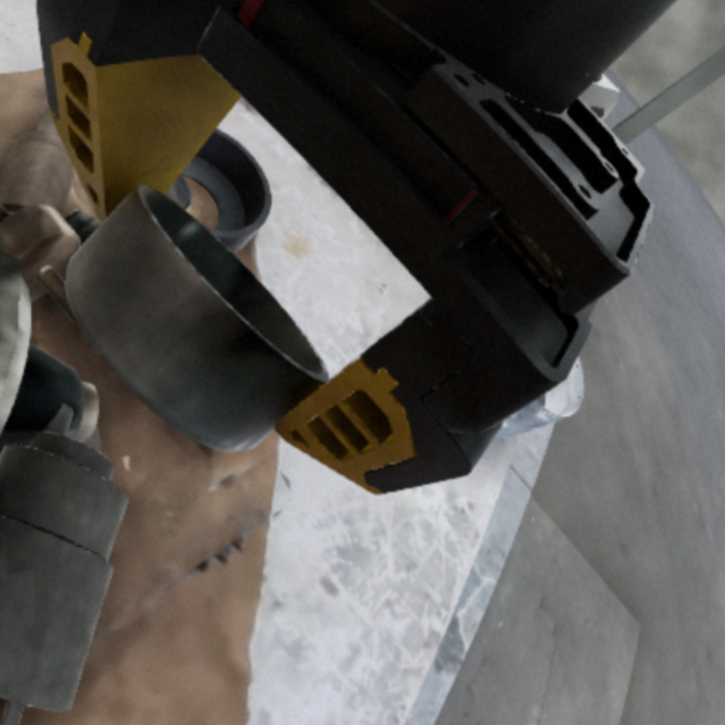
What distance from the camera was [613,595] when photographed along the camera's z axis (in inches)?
53.42

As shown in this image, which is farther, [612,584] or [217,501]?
[612,584]

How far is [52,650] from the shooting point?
0.139 metres

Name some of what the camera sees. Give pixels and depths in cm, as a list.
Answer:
- round metal cup (211,377): 12.2 cm

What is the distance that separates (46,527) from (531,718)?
1.158m

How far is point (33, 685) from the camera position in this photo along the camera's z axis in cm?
13.1

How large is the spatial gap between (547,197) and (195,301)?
2.91 inches

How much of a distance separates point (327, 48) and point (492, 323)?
0.041 m

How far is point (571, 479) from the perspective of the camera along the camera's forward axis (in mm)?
1429

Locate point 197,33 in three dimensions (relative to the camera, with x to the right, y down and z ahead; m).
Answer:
(-0.033, -0.069, 0.112)

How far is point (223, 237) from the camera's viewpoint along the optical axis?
273mm

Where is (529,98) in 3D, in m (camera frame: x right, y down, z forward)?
(0.024, -0.038, 0.080)

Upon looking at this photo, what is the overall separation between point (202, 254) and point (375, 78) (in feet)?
0.383

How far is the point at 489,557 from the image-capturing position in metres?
1.037

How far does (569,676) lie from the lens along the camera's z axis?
1.137 metres

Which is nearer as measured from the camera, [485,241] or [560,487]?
[485,241]

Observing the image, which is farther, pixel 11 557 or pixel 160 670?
pixel 160 670

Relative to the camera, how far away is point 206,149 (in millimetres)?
310
